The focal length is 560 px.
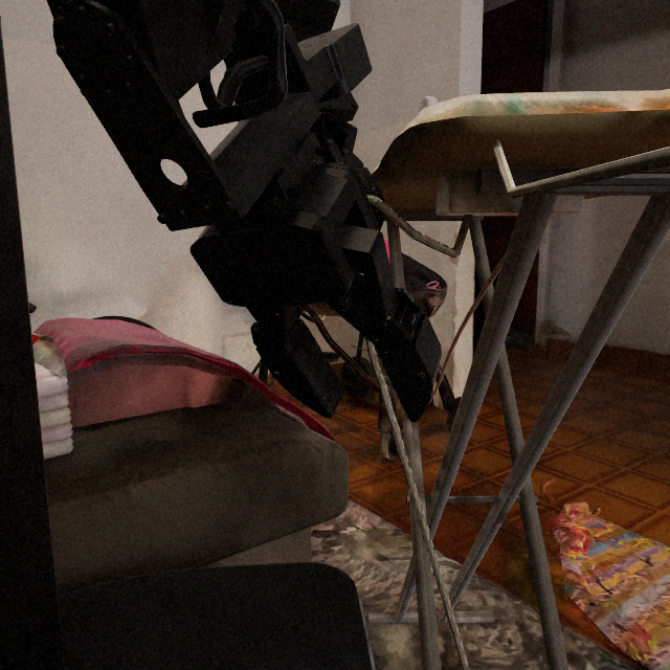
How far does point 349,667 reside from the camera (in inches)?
22.32

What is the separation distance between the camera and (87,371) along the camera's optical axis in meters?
1.012

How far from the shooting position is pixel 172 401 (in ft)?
3.687

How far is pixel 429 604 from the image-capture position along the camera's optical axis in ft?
1.957

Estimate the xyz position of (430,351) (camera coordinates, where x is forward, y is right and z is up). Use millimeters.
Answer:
(322, 55, -9)

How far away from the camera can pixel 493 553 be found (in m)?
1.304

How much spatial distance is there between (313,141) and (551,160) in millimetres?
137

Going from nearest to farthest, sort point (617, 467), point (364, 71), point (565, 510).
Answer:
point (364, 71)
point (565, 510)
point (617, 467)

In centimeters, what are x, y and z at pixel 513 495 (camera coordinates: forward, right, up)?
(63.7, 20.1, -18.1)

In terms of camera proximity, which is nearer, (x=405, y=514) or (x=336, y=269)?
(x=336, y=269)

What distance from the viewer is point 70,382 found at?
991 mm

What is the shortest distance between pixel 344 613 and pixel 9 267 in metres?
0.502

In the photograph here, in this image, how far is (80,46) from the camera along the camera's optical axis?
0.653ft

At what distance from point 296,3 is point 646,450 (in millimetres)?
1956

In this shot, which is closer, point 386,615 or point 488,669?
point 488,669

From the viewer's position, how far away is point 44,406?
88.7 centimetres

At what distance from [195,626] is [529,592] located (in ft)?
2.616
